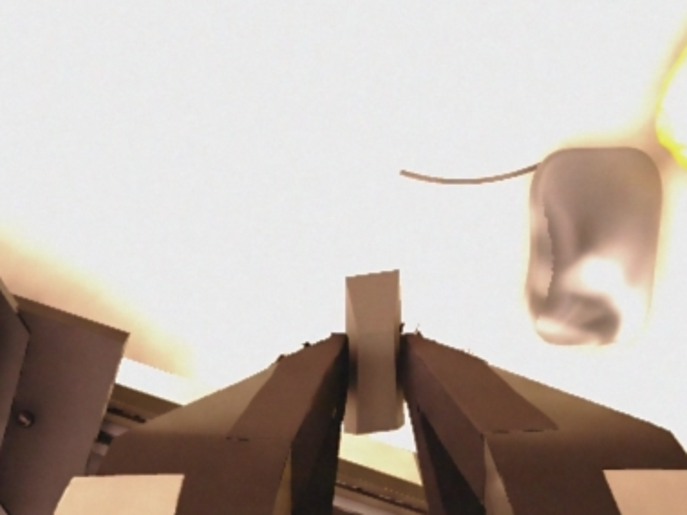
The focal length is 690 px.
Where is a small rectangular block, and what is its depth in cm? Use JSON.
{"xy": [378, 351], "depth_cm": 15.1}
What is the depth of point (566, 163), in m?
0.314
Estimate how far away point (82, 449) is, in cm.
32.2
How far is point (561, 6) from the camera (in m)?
0.304
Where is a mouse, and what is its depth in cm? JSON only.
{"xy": [577, 299], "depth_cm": 31.7}
